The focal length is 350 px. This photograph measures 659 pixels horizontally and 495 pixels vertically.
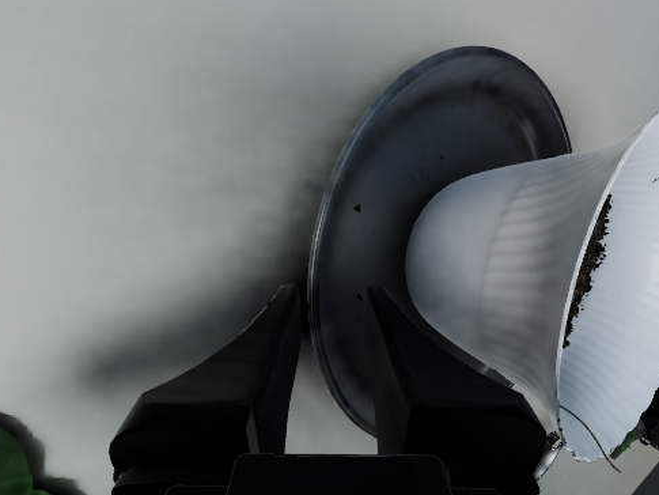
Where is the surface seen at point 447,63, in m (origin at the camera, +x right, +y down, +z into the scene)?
(0.049, -0.075, 0.147)

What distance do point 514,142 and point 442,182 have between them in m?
0.06

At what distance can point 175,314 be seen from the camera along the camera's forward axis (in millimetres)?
119

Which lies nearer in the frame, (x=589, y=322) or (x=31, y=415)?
(x=31, y=415)

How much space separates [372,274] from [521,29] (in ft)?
0.52

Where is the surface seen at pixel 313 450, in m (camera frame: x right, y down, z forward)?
(-0.008, 0.098, 0.161)

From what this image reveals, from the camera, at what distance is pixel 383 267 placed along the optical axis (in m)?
0.17

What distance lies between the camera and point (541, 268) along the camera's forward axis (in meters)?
0.10

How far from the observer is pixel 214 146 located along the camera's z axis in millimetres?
118

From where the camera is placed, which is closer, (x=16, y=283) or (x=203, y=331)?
(x=16, y=283)

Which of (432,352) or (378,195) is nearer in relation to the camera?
(432,352)

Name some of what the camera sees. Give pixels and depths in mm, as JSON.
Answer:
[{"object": "white pot", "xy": [507, 245], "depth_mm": 113}]

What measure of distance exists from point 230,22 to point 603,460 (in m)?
0.58

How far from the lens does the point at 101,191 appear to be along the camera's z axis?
103mm

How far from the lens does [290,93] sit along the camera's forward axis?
0.13 m

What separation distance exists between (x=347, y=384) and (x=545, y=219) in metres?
0.11

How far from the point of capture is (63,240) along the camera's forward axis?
0.10 metres

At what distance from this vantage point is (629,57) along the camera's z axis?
0.871ft
